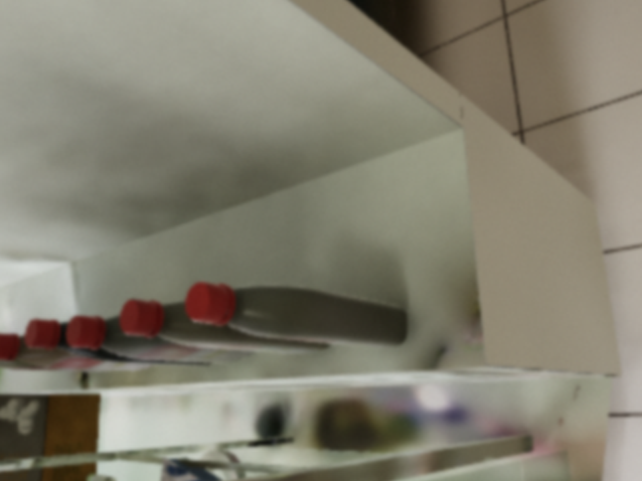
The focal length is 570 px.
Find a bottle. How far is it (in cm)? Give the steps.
Position in the image: (335, 316)
Edge pixels: (294, 339), (299, 285)
Apparent size = sqrt((299 - 294)^2 + (339 - 285)^2) = 54 px
Real size: about 5.5 cm
Distance from the camera = focal length * real size / apparent size = 570 * 5.5 / 54 = 58.1 cm
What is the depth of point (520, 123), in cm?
129.3
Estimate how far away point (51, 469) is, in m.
1.142
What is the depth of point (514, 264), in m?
0.754
